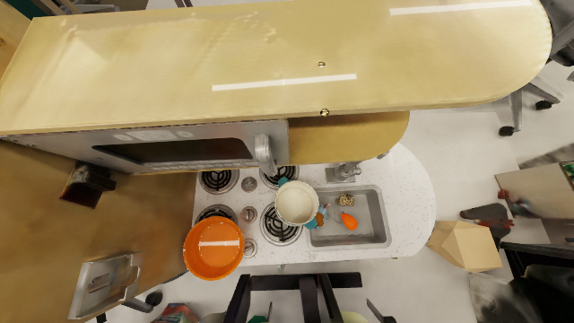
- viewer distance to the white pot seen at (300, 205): 536 mm.
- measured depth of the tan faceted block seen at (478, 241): 853 mm.
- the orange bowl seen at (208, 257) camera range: 495 mm.
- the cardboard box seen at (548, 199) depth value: 895 mm.
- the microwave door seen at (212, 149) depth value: 261 mm.
